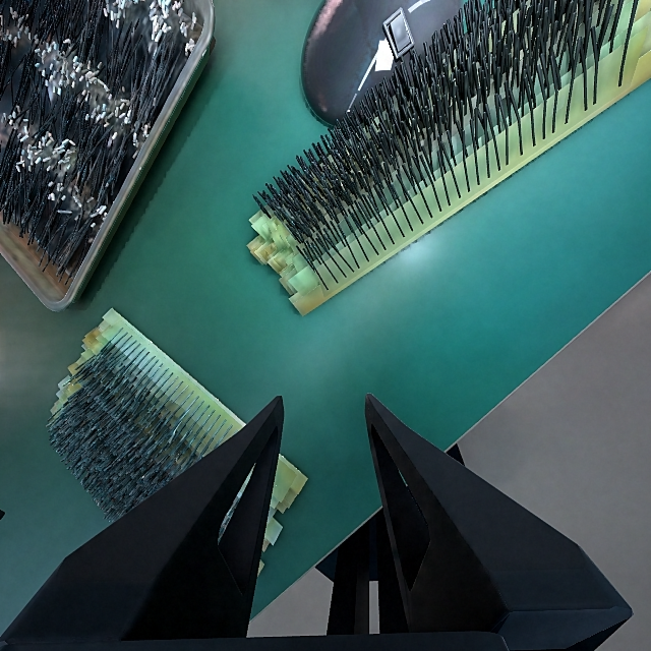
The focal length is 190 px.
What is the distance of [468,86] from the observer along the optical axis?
134 millimetres

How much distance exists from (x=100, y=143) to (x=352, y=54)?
0.989 feet

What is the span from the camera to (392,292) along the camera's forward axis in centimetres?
17.6

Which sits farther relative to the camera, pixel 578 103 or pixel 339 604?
pixel 339 604

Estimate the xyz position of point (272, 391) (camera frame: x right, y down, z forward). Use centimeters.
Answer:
(-5.6, 6.9, 20.2)

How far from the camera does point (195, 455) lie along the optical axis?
0.684 ft

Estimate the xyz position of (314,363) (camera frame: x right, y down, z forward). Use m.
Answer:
(-0.011, 0.038, 0.192)

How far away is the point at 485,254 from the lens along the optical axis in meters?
0.160

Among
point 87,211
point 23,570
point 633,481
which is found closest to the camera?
point 87,211

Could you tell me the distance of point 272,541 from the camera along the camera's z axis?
192 millimetres

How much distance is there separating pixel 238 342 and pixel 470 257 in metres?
0.234

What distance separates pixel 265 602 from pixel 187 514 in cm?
30.2

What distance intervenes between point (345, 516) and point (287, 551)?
77 mm

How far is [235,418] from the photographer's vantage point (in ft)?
0.686

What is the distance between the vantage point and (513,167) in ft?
0.498

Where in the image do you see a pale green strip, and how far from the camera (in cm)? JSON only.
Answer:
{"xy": [533, 126], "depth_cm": 14.1}

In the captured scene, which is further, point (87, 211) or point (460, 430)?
point (87, 211)

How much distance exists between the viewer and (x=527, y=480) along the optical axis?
2.508 feet
